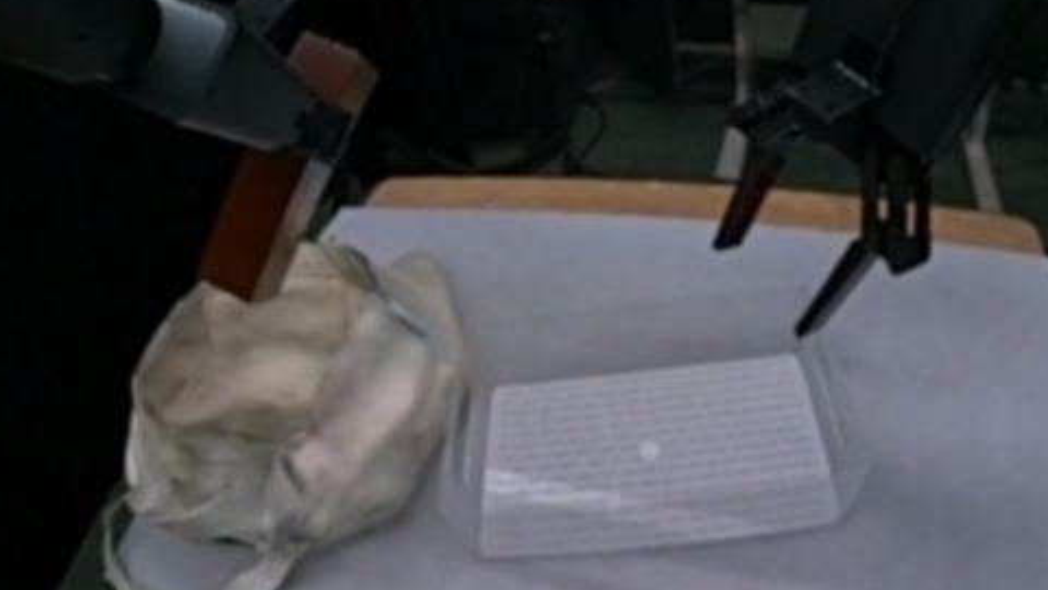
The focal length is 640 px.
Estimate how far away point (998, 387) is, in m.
0.424
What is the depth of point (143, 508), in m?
0.410
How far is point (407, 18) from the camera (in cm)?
165.5
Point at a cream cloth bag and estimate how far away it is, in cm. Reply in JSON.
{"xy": [343, 390], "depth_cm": 40.5}
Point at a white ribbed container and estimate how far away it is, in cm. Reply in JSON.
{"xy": [749, 416], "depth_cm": 44.9}
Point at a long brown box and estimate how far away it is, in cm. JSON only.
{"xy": [245, 252], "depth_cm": 38.6}
